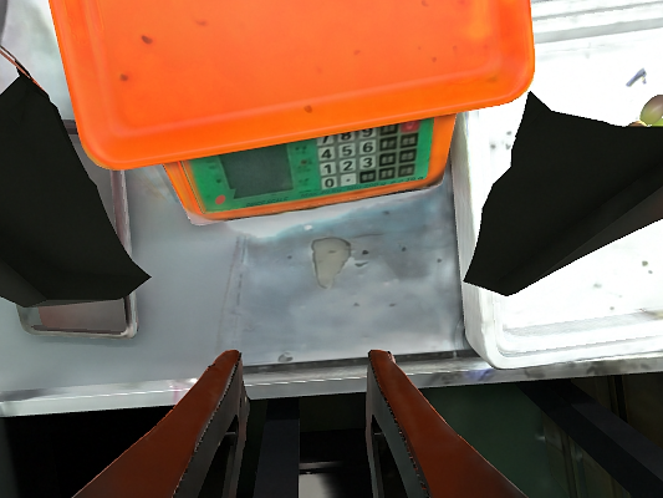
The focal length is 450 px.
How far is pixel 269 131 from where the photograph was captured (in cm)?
29.4

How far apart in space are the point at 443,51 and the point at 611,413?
562 millimetres

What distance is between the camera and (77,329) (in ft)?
1.357

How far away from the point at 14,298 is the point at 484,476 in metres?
0.063

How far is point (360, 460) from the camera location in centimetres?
108.8

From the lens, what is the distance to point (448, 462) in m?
0.064

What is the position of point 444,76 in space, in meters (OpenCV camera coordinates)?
(0.075, -0.115, 0.306)

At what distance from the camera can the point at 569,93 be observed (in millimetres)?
412

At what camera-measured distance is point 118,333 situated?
0.407 meters

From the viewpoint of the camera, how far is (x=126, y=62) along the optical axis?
0.951 ft

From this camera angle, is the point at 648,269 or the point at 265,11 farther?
the point at 648,269

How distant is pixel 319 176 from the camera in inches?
14.81

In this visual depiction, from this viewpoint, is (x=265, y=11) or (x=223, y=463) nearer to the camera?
(x=223, y=463)

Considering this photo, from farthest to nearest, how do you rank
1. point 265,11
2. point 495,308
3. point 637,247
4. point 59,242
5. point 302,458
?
1. point 302,458
2. point 637,247
3. point 495,308
4. point 265,11
5. point 59,242

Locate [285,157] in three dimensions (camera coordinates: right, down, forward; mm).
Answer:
(-36, -72, 355)

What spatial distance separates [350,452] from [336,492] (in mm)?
151

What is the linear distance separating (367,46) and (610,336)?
12.82 inches

